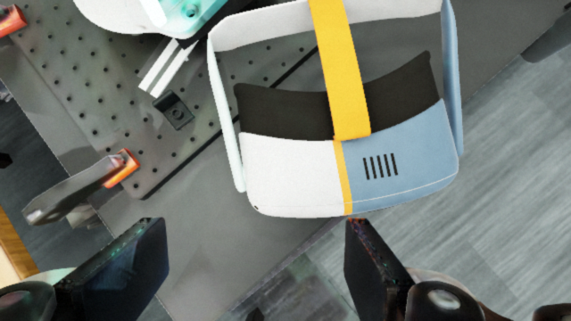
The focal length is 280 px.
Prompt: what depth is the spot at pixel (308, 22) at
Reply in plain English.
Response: Looking through the camera, the spot at pixel (308, 22) is about 243 mm away.

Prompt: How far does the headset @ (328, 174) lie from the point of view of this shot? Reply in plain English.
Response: In this image, the depth of the headset @ (328, 174) is roughly 200 mm.

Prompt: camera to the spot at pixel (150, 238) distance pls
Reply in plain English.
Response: The image puts the spot at pixel (150, 238) at a depth of 83 mm.

